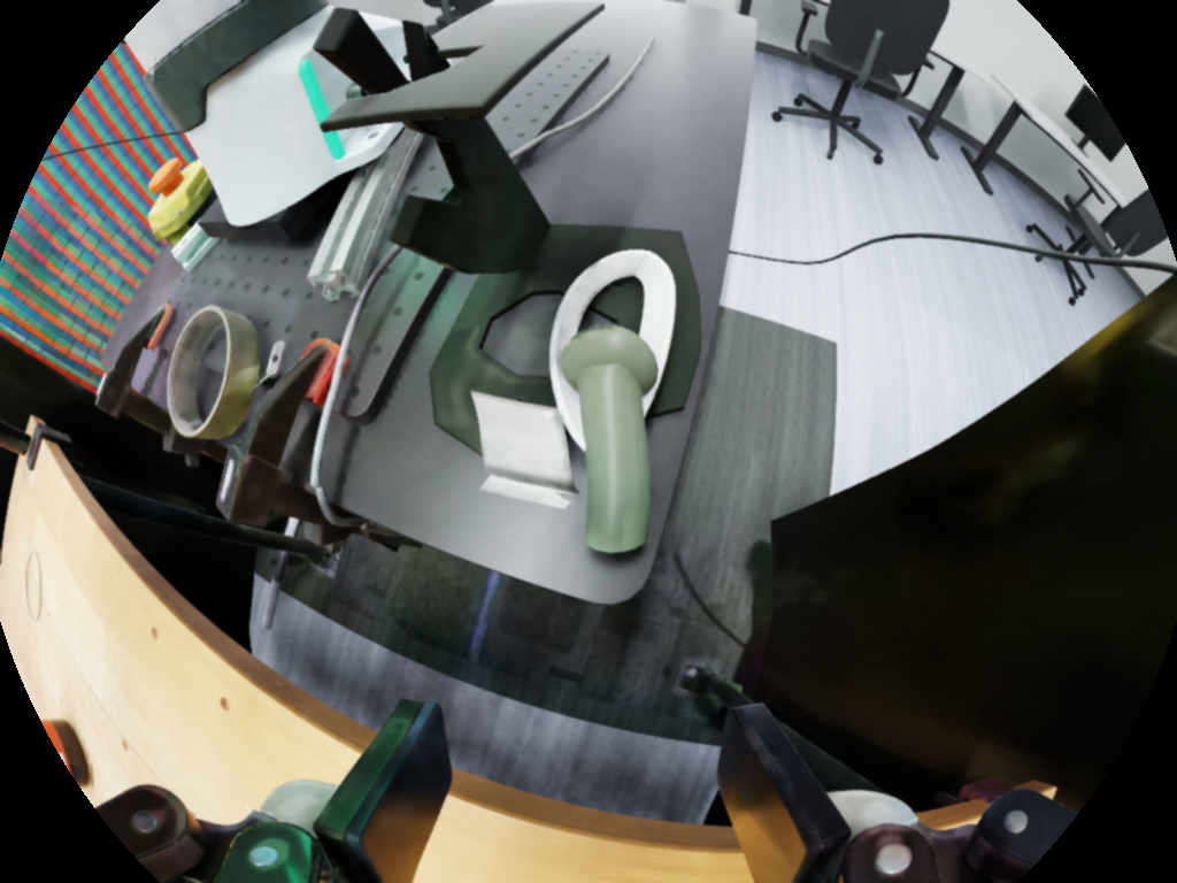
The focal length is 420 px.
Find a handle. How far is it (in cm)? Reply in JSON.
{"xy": [612, 363], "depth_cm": 16.4}
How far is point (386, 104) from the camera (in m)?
0.078
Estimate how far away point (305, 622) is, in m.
0.934
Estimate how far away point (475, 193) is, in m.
0.147
